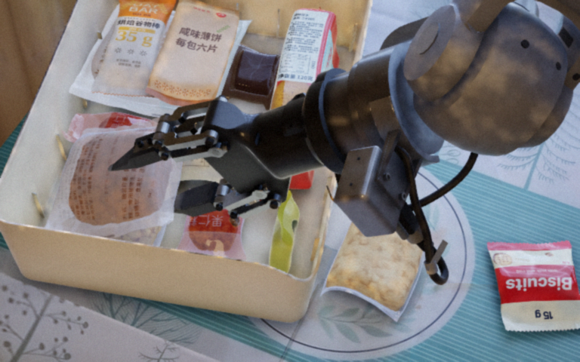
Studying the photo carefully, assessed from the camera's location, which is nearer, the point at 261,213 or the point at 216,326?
the point at 216,326

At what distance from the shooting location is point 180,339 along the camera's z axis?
83.5 cm

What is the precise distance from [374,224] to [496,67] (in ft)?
0.394

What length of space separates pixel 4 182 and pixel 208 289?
0.570ft

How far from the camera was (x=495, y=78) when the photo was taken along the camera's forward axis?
63.1cm

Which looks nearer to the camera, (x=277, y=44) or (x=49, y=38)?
(x=277, y=44)

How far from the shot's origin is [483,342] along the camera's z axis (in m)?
0.836

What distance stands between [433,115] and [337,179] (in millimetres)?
115

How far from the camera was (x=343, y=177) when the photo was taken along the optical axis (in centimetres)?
66.4

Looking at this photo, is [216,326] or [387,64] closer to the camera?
[387,64]

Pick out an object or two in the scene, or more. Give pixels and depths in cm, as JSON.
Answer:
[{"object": "beige cracker pack", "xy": [183, 51], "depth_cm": 94.9}]

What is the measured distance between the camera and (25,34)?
3.575ft

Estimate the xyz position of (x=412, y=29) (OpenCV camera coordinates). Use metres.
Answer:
(0.082, -0.101, 0.724)

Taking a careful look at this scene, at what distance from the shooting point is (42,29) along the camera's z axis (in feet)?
3.533

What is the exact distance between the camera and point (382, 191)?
0.662m

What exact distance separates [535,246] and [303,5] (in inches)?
11.98

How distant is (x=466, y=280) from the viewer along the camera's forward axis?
87.0 cm

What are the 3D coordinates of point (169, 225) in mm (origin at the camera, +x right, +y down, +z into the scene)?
(-99, 36, 896)
